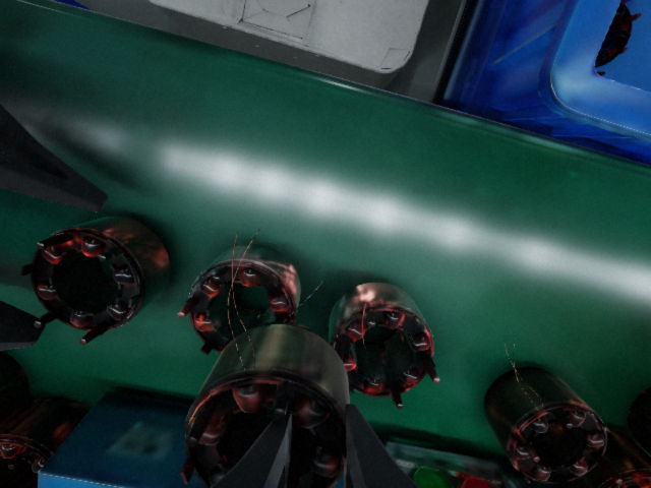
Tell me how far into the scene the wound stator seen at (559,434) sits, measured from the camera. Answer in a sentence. From where the picture was taken, the wound stator seen at (559,434) is about 18.5 cm away.
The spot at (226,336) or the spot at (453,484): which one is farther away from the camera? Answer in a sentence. In this photo, of the spot at (226,336) and the spot at (453,484), the more distant one is the spot at (453,484).
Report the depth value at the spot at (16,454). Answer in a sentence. Relative to the camera, the spot at (16,454) sits at a depth of 17.1 cm.
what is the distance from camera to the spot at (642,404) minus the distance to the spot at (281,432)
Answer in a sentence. The distance from the camera to the spot at (642,404) exceeds that to the spot at (281,432) by 10.8 cm.
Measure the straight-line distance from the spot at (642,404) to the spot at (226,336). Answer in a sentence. The direct distance between the spot at (642,404) and the spot at (226,336) works out to 23.6 cm.
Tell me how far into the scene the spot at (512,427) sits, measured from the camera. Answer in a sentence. The spot at (512,427) has a depth from the camera of 16.9 cm.
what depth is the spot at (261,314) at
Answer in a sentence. The camera is separated from the spot at (261,314) by 18.1 cm.
